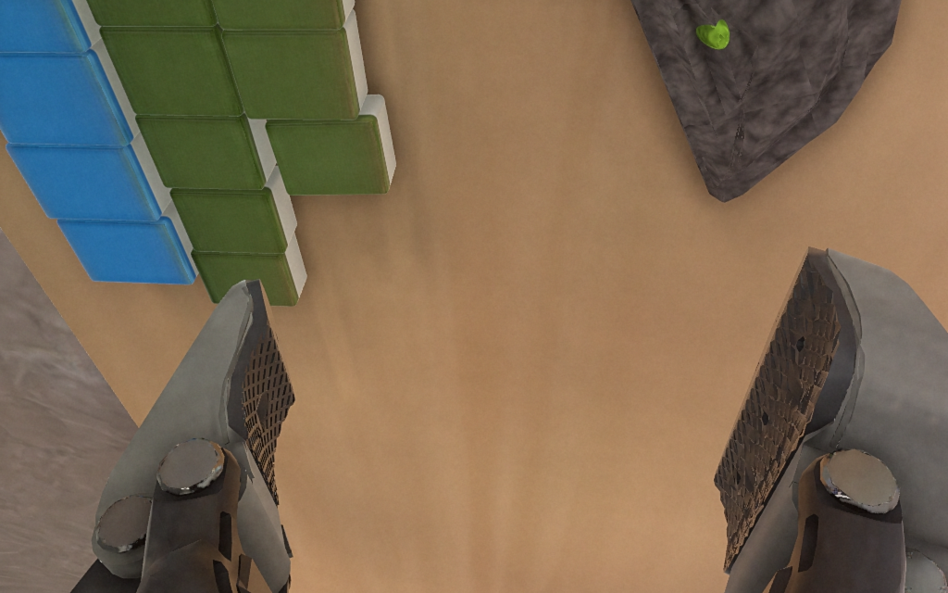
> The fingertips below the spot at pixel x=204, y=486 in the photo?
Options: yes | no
no
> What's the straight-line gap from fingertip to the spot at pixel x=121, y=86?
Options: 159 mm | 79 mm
159 mm
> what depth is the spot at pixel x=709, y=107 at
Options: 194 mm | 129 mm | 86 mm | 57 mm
194 mm
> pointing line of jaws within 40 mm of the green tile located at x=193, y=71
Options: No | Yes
No
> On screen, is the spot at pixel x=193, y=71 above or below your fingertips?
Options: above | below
above
